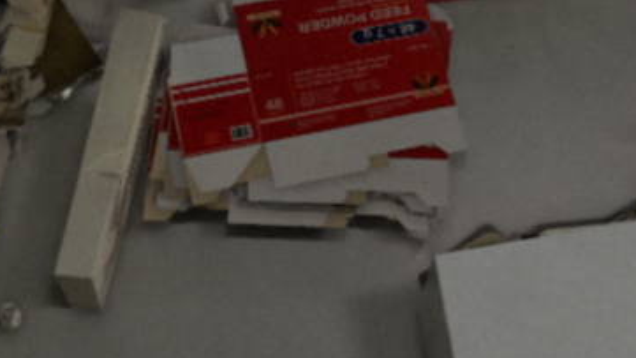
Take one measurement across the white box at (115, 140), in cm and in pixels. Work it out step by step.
Real size ≈ 34.3 cm
Opposite edges: (74, 308), (148, 10)
Apparent size = sqrt((148 - 74)^2 + (308 - 10)^2) = 307 px
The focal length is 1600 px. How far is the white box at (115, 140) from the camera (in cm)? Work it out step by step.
Depth = focal length * real size / apparent size = 1600 * 34.3 / 307 = 178.8 cm
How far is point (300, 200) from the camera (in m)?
1.82
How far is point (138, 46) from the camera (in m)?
1.84
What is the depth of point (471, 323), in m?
1.66
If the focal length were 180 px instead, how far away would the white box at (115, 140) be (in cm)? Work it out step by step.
Depth = focal length * real size / apparent size = 180 * 34.3 / 307 = 20.1 cm
